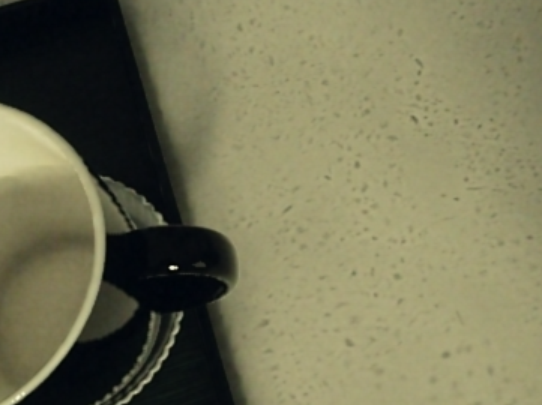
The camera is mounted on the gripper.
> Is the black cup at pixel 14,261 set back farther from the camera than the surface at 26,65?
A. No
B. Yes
A.
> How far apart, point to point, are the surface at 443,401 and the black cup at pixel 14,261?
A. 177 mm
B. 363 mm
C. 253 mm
A.
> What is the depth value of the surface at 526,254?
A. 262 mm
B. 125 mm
A.
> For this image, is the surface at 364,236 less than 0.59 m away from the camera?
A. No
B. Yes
B.
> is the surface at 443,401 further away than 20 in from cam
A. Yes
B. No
B.
